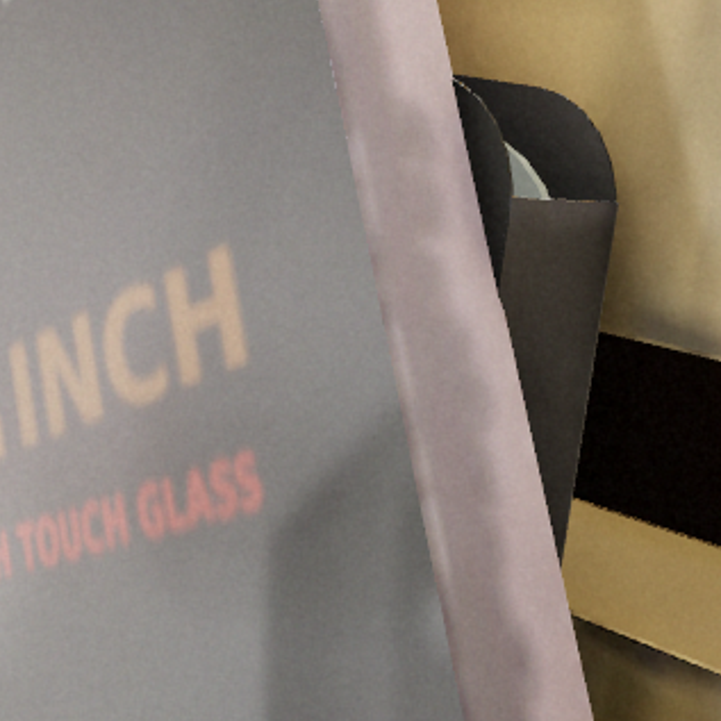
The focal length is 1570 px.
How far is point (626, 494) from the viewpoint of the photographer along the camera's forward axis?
0.144 m

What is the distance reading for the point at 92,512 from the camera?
0.400ft

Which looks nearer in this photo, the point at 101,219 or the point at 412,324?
the point at 412,324

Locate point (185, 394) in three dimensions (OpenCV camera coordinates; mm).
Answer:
(-12, 2, 113)

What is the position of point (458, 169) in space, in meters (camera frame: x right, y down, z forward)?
(0.007, -0.013, 0.105)

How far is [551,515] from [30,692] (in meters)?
0.046

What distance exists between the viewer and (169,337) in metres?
0.114

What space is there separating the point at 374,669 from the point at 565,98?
0.142 ft

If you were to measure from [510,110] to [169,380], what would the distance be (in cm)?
3.3

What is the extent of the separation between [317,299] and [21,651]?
4.7cm

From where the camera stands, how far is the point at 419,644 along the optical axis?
0.096 meters

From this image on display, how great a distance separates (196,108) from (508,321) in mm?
27

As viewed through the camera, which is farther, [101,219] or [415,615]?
[101,219]

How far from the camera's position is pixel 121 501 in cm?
11.9

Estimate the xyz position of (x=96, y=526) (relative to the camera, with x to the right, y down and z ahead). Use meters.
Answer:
(-0.020, 0.013, 0.121)

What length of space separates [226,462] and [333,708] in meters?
0.018

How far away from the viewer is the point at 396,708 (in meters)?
0.098

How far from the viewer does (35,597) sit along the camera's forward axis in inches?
5.06

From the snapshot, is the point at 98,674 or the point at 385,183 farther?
the point at 98,674

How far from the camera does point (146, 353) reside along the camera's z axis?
116 mm

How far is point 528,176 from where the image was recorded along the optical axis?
0.363ft
